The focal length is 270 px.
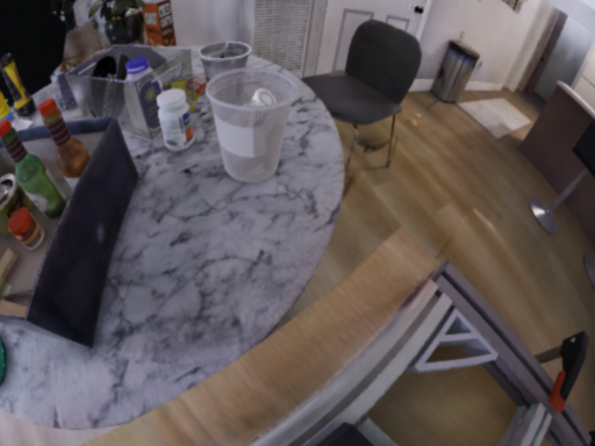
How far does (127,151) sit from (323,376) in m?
0.372

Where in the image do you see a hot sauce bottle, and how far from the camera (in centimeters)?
(72,168), 25.5 centimeters

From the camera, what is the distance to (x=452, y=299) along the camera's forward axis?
8.98 inches

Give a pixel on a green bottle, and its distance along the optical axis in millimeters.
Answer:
(37, 188), 245 millimeters

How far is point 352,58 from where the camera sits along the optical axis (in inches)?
49.14

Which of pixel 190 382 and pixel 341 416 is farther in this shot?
pixel 190 382

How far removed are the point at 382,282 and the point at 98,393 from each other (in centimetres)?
34.0

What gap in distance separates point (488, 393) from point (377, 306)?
17.9cm

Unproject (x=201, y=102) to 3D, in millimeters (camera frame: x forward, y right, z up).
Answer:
(506, -201, 255)

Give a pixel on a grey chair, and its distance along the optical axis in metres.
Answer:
(353, 91), 1.197 metres

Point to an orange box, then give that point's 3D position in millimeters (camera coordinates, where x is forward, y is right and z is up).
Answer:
[157, 27], at (690, -493, 702)

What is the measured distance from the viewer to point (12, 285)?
0.225m

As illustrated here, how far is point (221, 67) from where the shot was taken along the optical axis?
0.394 meters

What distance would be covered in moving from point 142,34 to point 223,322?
1.098 metres

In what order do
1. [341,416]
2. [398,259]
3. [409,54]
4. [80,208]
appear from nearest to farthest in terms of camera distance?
[341,416] < [80,208] < [398,259] < [409,54]

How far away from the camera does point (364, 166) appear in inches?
61.83

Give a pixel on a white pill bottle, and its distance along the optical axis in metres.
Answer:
(176, 120), 0.363 metres

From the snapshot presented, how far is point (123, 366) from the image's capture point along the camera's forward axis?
223 millimetres

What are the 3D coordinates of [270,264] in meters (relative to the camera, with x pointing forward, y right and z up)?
(0.323, -0.033, -0.050)

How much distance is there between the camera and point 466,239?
1.357m

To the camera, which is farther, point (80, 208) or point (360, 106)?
point (360, 106)

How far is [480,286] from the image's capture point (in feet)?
3.913
